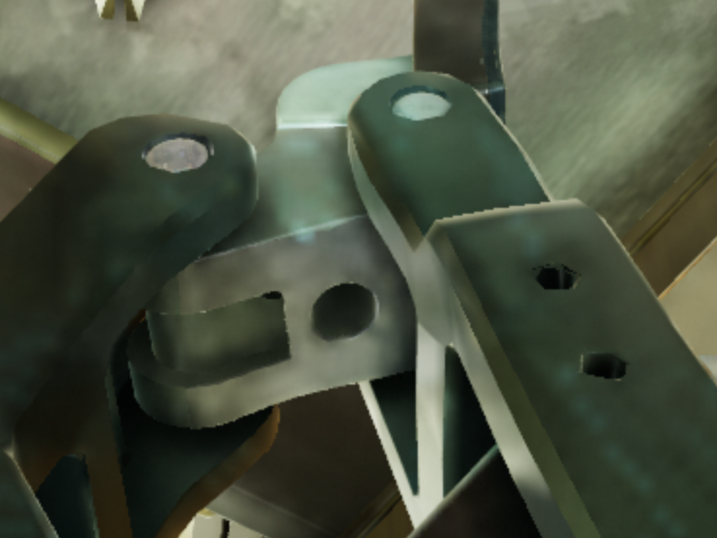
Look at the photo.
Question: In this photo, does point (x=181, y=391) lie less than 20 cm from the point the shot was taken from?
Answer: yes

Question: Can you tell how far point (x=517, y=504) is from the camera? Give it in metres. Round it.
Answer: Roughly 0.09 m from the viewpoint.

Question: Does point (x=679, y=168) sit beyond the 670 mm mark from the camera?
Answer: no

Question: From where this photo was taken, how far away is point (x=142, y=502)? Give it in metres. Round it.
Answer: Depth: 0.12 m.

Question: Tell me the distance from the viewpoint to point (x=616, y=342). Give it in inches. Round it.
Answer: Roughly 4 in from the viewpoint.

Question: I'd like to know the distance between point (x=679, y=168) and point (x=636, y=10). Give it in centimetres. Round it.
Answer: I'd say 5 cm.

